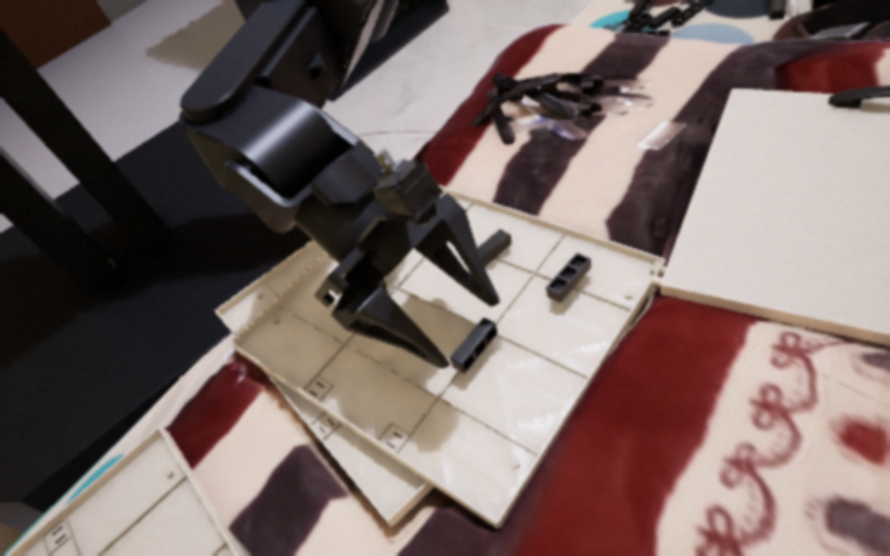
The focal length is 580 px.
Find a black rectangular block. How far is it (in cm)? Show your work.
Pixel: (468, 344)
Edge pixels: (455, 368), (492, 321)
Apparent span = √((492 − 455)² + (368 − 321)²) = 60 px
True span ≈ 4.5 cm
Distance from the camera = focal length × true span ÷ apparent span = 580 × 4.5 ÷ 60 = 43.5 cm
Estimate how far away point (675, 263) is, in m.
0.448
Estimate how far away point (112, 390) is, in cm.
71.5
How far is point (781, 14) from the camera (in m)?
0.660
